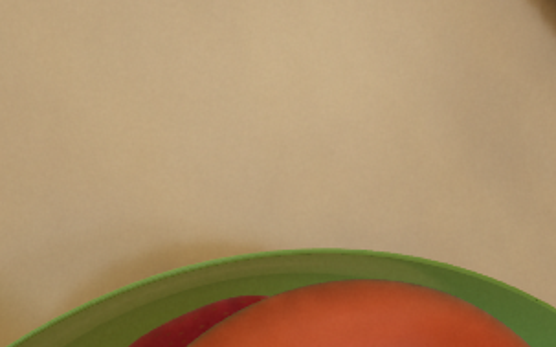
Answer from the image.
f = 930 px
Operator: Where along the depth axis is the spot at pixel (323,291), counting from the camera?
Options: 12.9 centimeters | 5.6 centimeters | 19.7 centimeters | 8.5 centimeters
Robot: 12.9 centimeters
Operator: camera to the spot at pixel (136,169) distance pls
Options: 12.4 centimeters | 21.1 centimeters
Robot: 21.1 centimeters
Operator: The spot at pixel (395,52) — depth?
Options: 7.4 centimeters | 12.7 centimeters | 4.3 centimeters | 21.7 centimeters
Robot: 21.7 centimeters
